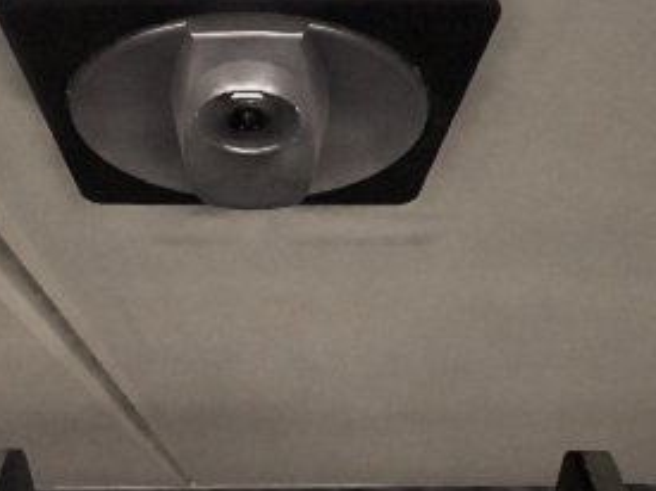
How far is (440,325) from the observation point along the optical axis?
353mm

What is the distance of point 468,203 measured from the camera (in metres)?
0.23

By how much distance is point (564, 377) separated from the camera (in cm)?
45.9

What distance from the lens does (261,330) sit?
35.3 cm

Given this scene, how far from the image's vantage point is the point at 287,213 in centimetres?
23.6

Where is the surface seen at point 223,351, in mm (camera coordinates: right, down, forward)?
(-50, 50, 387)

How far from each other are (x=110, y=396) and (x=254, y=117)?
363 millimetres

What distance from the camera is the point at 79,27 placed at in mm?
145

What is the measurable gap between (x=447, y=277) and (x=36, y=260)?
139 millimetres

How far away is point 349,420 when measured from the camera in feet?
1.92

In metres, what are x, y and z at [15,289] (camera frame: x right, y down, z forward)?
(-0.111, 0.016, 0.289)

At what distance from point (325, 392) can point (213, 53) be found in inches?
14.17

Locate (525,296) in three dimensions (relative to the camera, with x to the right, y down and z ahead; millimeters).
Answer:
(74, 20, 317)

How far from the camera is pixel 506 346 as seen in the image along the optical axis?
0.39m

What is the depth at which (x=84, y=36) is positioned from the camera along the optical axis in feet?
0.48
